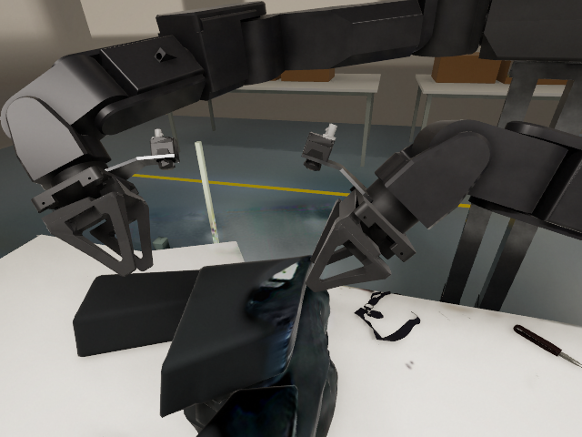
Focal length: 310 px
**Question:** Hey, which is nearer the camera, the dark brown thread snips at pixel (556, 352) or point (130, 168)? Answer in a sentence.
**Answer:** Pretty sure it's point (130, 168).

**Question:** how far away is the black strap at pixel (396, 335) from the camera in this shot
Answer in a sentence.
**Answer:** I'd say 59 centimetres.

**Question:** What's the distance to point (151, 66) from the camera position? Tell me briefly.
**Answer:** Roughly 37 centimetres.

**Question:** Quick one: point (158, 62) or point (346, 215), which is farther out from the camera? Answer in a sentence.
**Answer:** That would be point (158, 62).

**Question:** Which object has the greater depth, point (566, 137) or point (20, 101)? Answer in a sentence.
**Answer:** I'd go with point (20, 101).

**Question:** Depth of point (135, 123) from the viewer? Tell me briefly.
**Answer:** Roughly 37 centimetres from the viewpoint.

